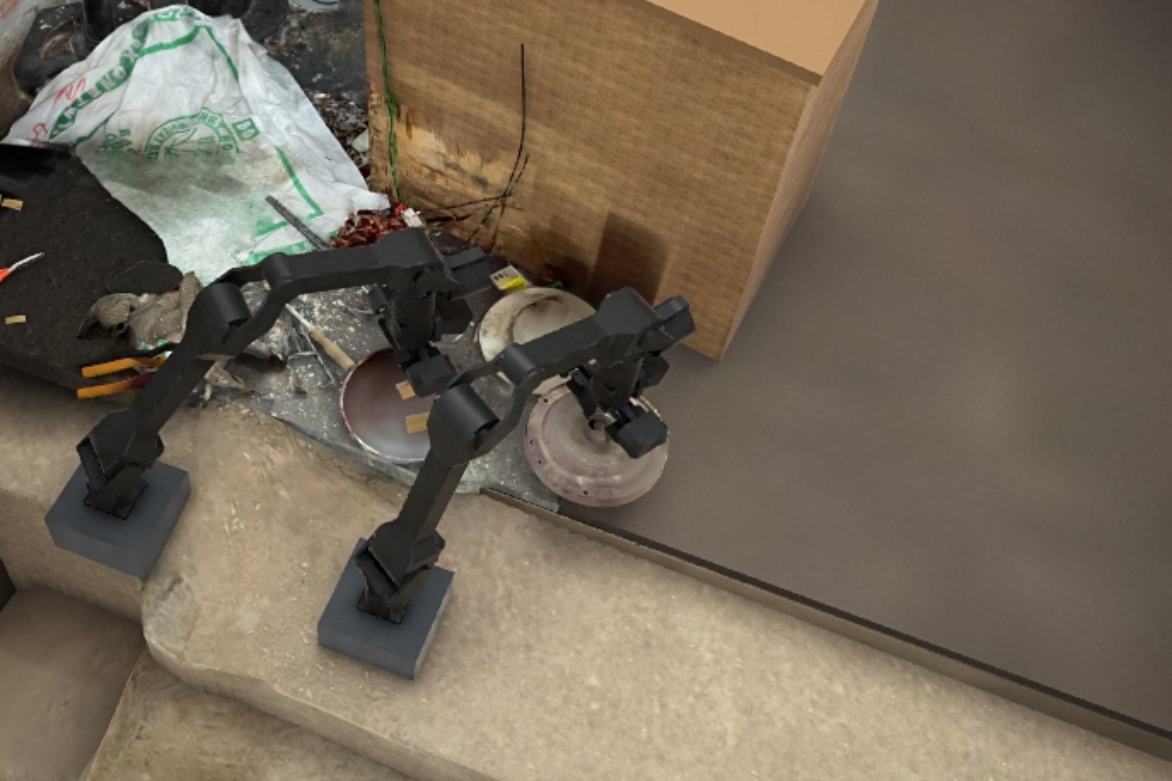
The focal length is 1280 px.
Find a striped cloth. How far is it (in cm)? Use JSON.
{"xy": [137, 328], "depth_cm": 185.6}
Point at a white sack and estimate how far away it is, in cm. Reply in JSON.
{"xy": [219, 116], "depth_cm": 209.1}
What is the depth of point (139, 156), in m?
2.05
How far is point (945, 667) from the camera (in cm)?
179.6
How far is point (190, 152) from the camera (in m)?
2.06
